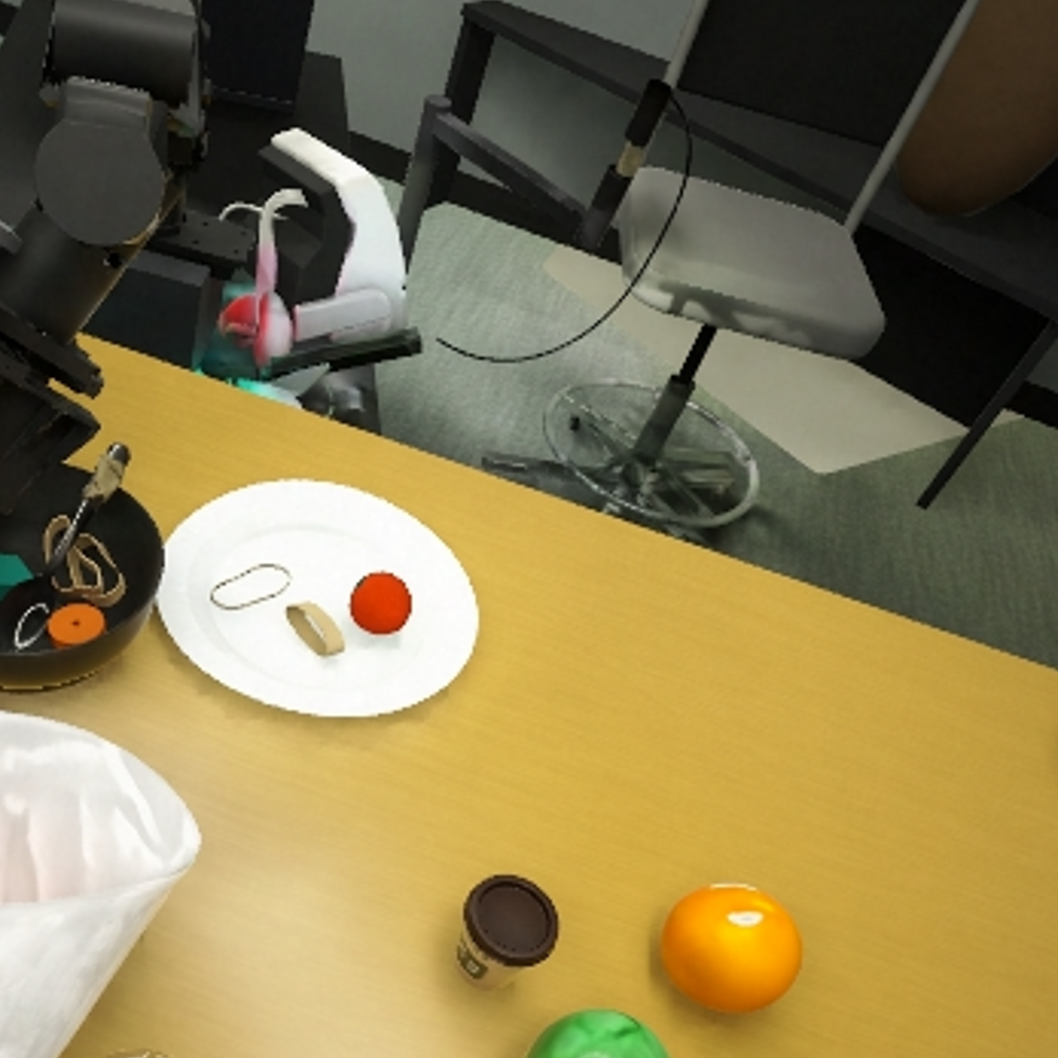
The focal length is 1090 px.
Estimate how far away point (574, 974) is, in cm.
61.9
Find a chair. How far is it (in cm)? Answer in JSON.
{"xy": [812, 300], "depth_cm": 176.9}
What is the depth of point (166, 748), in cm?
66.1
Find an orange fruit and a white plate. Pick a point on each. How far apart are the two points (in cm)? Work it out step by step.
Orange fruit: at (727, 931), depth ≈ 59.5 cm
White plate: at (410, 663), depth ≈ 74.7 cm
Difference across the image ≈ 21.9 cm
Depth difference = 74.7 − 59.5 = 15.2 cm
Distance = √(difference across the image² + depth difference²) = √(21.9² + 15.2²) = 26.7 cm
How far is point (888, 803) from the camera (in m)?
0.769
